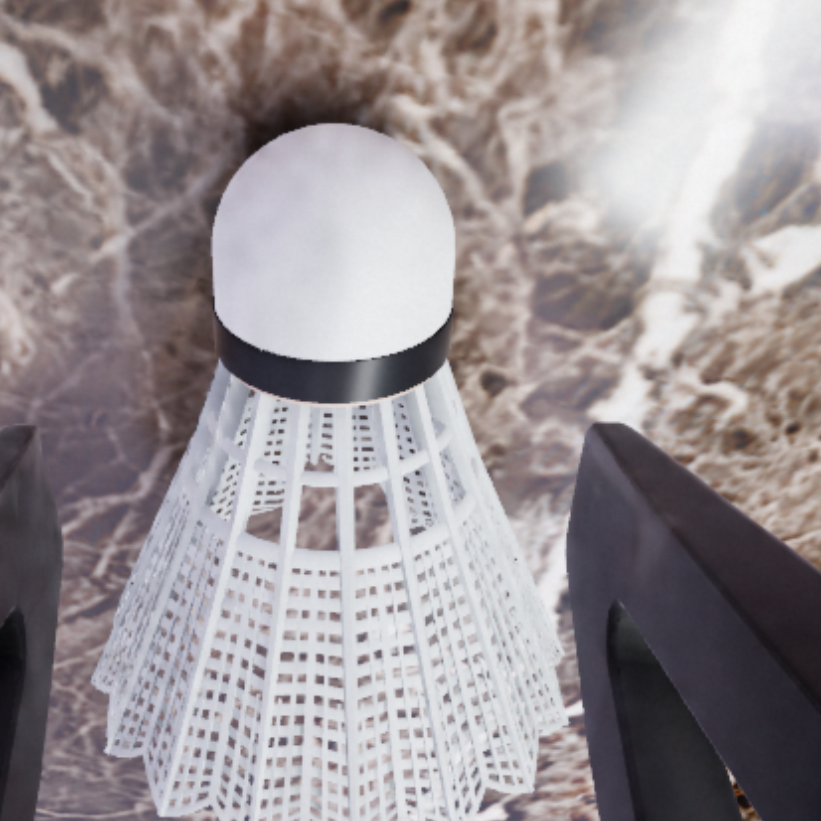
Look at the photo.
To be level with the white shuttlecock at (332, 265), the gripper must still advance 3.2 cm.
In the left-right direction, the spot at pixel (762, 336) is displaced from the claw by 5.9 cm to the right.
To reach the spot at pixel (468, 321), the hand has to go right.
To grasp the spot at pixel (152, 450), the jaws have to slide left.
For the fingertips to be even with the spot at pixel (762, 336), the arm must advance 6.0 cm.
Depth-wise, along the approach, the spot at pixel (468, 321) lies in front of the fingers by 6.0 cm.
